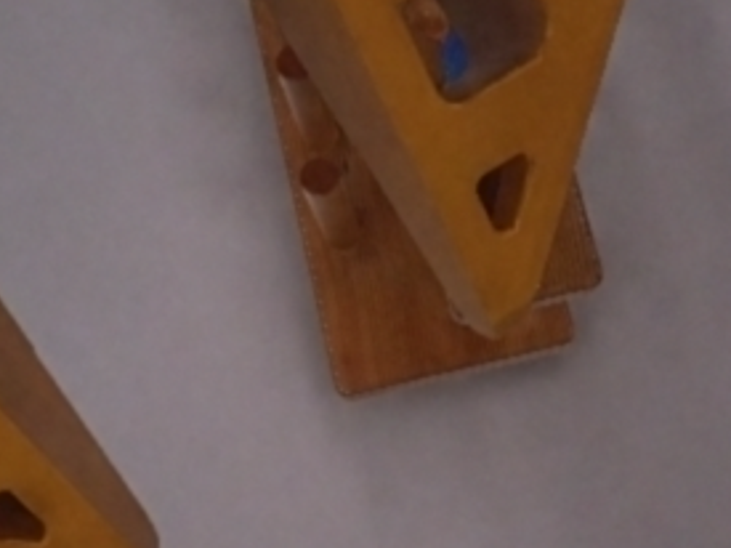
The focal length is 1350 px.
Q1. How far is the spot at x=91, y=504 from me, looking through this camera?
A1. 11.0 centimeters.

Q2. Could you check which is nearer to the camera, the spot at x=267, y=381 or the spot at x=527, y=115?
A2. The spot at x=527, y=115.

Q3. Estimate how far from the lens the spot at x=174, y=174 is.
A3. 40.3 centimeters.

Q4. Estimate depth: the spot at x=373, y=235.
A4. 37.8 centimeters.

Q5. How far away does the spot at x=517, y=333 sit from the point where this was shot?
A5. 37.0 centimeters.

